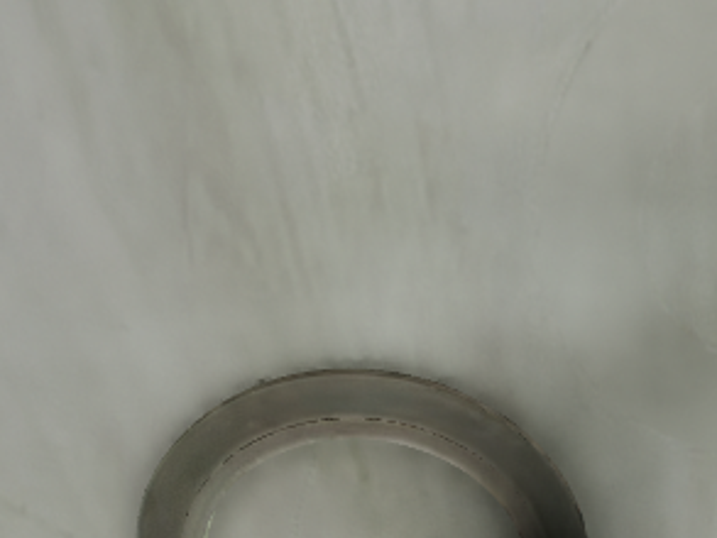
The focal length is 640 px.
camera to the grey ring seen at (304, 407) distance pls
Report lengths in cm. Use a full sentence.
The z-distance from the camera to the grey ring seen at (304, 407) is 13.7 cm.
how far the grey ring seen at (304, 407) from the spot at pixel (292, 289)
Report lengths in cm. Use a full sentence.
In the real scene, the grey ring seen at (304, 407) and the spot at pixel (292, 289) are separated by 2.5 cm, point to point.
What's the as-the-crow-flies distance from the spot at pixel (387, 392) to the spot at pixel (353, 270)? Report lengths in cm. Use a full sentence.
The spot at pixel (387, 392) and the spot at pixel (353, 270) are 2.6 cm apart.
